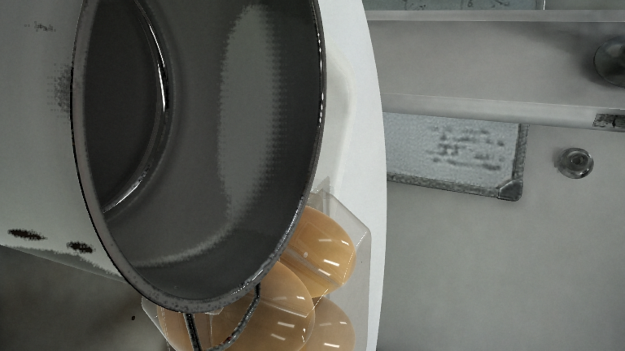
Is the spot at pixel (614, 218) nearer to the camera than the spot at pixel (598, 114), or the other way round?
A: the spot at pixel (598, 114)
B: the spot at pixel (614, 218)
A: the spot at pixel (598, 114)

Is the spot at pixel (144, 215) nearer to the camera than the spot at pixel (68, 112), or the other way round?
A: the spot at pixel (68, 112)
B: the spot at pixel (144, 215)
A: the spot at pixel (68, 112)

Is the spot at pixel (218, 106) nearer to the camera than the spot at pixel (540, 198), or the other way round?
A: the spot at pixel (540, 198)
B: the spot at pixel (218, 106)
B: the spot at pixel (218, 106)

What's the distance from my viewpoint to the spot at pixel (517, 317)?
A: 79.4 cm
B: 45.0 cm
A: 79.4 cm

